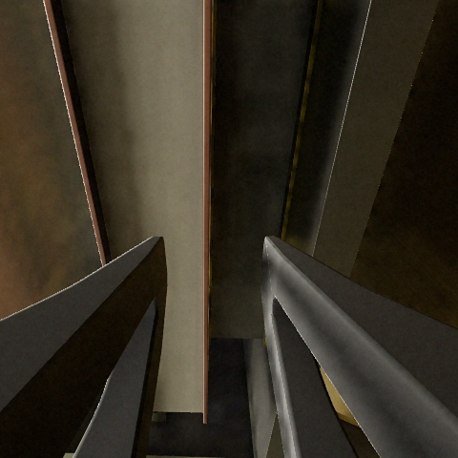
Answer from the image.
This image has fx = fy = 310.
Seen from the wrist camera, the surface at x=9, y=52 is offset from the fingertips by fourteen centimetres to the left.
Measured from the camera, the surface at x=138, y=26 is eight centimetres away.
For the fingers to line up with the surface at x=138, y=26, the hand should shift two centimetres to the left.
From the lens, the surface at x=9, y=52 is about twenty-two centimetres away.
